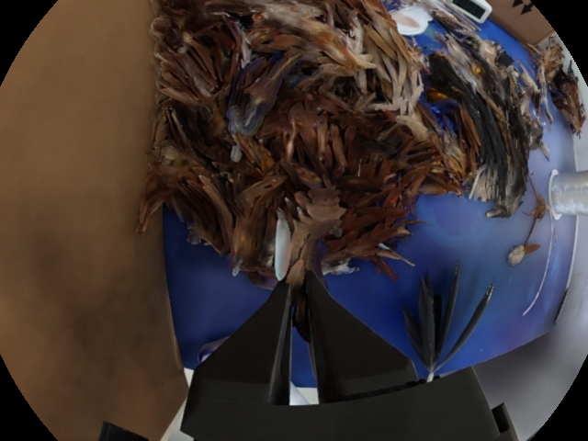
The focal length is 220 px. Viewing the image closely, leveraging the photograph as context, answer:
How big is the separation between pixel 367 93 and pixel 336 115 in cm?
5.2

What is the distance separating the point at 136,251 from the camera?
160 millimetres

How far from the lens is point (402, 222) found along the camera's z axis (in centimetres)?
19.1

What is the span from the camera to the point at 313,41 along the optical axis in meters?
0.126

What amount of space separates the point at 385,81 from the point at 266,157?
138 millimetres

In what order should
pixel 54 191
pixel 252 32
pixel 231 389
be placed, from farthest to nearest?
1. pixel 252 32
2. pixel 54 191
3. pixel 231 389

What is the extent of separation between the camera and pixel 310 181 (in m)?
0.146

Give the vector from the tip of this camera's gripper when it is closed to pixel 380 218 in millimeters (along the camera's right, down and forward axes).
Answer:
(66, -33, 50)

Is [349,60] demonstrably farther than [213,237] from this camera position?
No

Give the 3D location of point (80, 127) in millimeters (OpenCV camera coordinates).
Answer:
(-138, -60, 87)

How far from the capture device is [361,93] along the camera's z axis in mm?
161

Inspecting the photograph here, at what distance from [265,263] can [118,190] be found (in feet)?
0.446

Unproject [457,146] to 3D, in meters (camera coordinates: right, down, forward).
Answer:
(0.167, -0.076, 0.177)

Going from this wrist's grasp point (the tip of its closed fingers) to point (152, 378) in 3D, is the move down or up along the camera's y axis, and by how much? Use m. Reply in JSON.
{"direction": "down", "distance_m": 0.126}

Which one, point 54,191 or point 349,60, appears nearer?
point 54,191

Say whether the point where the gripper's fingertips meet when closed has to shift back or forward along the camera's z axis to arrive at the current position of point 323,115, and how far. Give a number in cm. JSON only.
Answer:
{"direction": "forward", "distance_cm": 5.4}

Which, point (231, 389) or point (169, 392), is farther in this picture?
point (169, 392)

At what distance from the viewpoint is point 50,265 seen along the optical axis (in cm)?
7.1

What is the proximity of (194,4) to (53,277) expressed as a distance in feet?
0.871

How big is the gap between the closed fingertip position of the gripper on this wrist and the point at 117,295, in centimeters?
14.6

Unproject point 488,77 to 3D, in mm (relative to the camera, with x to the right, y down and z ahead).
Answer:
(263, -193, 173)

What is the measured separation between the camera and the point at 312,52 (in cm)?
13.3

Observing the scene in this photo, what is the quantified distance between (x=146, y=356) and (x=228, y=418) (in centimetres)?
19.5

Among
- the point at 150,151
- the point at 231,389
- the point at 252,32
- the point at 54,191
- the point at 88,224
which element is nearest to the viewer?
the point at 231,389

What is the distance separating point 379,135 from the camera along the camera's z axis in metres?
0.174

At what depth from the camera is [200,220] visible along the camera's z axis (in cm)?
18.0

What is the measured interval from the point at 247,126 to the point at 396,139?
0.425 ft
